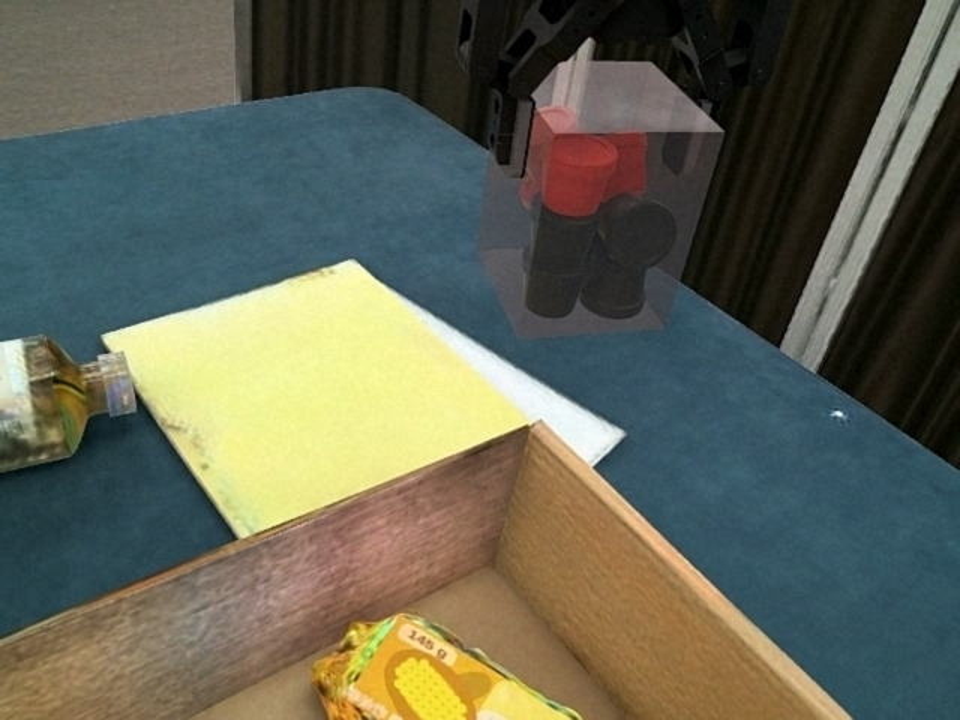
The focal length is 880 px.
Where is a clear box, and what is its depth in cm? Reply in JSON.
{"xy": [591, 177], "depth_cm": 37.4}
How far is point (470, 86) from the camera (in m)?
1.30
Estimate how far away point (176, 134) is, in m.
0.92
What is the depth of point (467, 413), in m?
0.62
